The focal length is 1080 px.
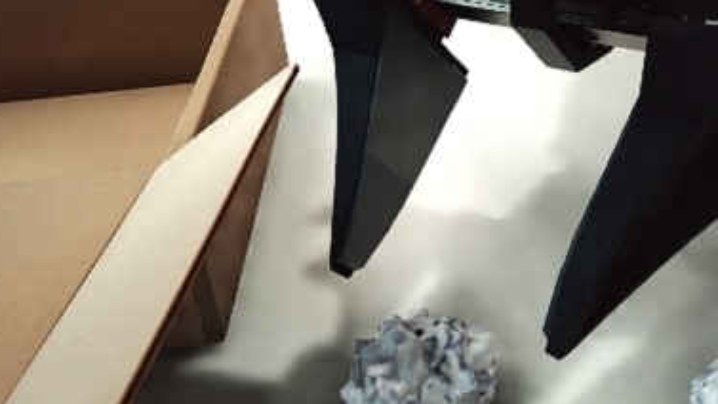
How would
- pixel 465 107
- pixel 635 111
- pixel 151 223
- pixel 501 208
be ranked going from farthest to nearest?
1. pixel 465 107
2. pixel 501 208
3. pixel 635 111
4. pixel 151 223

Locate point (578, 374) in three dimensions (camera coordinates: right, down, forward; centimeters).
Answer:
(5.8, 4.6, 28.7)

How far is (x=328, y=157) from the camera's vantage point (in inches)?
16.13

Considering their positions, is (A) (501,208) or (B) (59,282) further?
(A) (501,208)

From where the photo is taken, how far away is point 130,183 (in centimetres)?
28.0

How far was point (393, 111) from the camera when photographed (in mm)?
300

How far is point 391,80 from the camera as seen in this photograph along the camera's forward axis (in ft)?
0.978

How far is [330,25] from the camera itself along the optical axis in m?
0.300

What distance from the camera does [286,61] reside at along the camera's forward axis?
0.467 m

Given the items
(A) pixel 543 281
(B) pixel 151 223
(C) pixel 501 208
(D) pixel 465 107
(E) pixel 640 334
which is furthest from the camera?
(D) pixel 465 107

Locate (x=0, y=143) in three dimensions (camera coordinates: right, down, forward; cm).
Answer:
(-14.9, -2.4, 45.3)

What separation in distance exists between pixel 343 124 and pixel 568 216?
0.095m

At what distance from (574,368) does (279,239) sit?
0.118 metres

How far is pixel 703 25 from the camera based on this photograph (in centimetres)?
23.0

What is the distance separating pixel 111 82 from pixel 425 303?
0.729 ft

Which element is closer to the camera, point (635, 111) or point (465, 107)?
point (635, 111)

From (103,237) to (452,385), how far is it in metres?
0.088

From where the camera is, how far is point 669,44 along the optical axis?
23.5 cm

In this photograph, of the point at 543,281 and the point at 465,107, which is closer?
the point at 543,281

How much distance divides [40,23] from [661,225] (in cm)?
30.3

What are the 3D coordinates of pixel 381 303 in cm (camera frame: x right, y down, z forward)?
(0.7, 3.1, 32.6)

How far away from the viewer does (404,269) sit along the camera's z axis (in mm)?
339

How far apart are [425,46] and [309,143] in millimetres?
119
